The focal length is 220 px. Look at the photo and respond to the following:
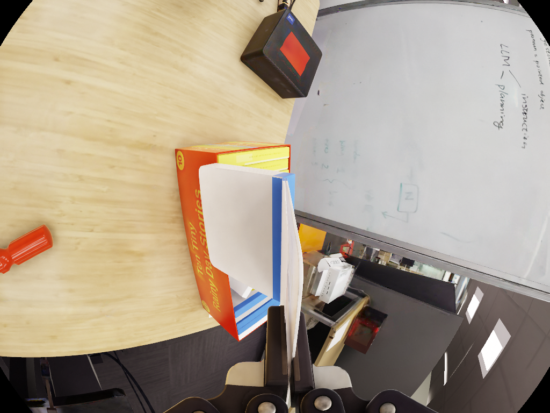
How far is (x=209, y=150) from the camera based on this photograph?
0.199m

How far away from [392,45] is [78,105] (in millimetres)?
953

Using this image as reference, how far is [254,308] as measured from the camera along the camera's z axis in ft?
0.946

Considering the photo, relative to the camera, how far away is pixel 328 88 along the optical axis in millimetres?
813

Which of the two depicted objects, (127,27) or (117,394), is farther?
(117,394)

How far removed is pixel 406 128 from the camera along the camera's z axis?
0.633 meters

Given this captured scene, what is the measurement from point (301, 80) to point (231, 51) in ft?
0.383

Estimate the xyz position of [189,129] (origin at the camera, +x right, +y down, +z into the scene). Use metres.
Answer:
(-0.108, -0.096, 0.250)

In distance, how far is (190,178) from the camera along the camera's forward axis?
230 mm

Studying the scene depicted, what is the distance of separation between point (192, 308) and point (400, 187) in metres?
0.710

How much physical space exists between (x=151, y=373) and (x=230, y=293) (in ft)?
5.449

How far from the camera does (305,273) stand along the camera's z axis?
1.961 meters

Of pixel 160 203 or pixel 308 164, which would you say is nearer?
pixel 160 203

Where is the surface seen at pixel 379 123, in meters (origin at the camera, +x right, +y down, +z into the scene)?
(0.380, -0.302, 0.696)

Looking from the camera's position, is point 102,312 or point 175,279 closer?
point 102,312

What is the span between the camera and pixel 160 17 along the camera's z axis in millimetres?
167

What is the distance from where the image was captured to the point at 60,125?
0.133 meters
